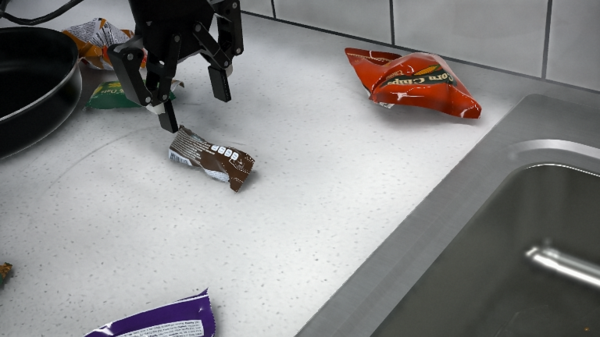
Prompt: Tell me how far into the scene the spot at pixel [545, 94] sits, measured from the camera. Answer in centimetres.
Response: The spot at pixel [545, 94] sits about 83.2 centimeters away.

Prompt: What's the difference between how far the spot at pixel [334, 117] is and how far the spot at pixel [233, 250] is from the camera in centimetres?
Response: 16.4 centimeters farther.

Prompt: Give the depth of the red chip bag seen at [427, 90] relative to the camera. Answer in centimetres.
Response: The camera is 77.1 centimeters from the red chip bag seen at [427, 90].

Prompt: At what distance from the camera does the dark brown wrapped snack bar seen at [216, 159] appear in centimetres?
Response: About 75.6 centimeters from the camera.

